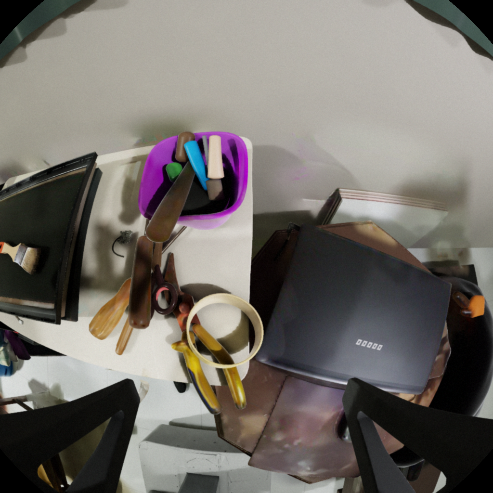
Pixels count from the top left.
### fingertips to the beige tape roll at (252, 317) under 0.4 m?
Yep.

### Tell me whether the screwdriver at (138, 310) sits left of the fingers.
Yep.

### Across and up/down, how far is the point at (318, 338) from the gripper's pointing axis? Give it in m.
right 0.11 and down 0.11

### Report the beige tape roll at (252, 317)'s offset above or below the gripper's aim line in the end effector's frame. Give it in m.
down 0.05

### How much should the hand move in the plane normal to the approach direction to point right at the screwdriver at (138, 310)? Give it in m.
left 0.12 and down 0.03

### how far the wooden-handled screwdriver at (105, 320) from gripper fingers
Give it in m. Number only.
0.24

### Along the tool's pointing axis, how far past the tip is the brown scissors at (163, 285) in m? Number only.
0.18

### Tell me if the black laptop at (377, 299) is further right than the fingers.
Yep.

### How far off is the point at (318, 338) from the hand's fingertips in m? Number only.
0.25

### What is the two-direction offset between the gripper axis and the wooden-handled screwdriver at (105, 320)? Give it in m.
left 0.18 and down 0.06

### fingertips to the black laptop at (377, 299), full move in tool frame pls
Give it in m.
right 0.21, down 0.06 and forward 0.22

